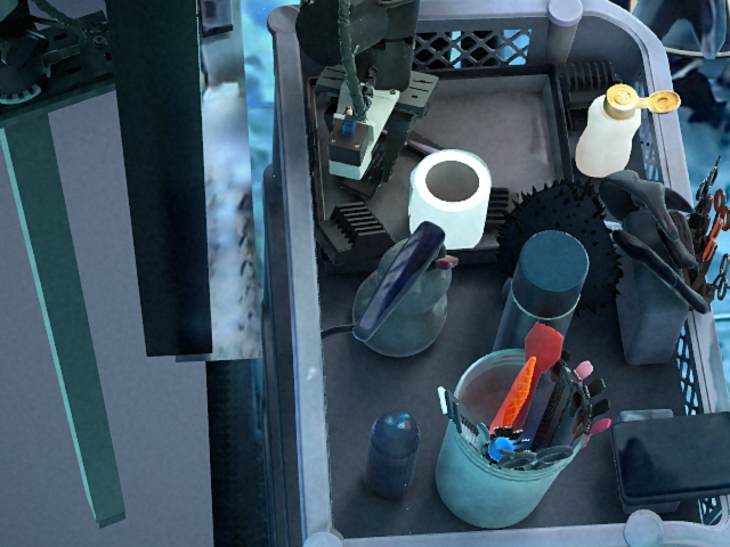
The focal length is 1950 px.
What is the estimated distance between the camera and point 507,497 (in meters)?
1.603

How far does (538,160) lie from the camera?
6.076ft

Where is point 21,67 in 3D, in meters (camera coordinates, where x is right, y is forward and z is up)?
(-0.311, 1.766, 0.186)

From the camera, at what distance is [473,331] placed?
1767 mm

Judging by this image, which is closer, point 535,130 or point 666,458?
point 666,458

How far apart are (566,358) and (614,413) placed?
171mm

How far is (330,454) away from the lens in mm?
1703

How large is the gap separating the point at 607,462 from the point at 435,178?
0.976ft

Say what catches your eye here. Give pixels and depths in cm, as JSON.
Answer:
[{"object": "white powder bottle", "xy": [616, 129], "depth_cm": 176.8}, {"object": "orange comb", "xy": [521, 393], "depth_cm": 154.5}, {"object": "black rectangular box", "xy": [664, 458], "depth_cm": 165.6}]

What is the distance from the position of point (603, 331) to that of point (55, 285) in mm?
696

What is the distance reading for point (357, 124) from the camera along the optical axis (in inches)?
66.43

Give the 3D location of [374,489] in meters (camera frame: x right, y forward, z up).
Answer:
(0.008, 1.675, -0.185)

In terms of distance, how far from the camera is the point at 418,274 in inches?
63.22

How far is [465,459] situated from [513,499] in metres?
0.062

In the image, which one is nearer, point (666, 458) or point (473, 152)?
point (666, 458)

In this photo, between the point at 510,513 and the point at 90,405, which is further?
the point at 90,405

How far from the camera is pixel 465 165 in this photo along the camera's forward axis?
1.749 meters

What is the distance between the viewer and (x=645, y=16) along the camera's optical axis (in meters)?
2.703
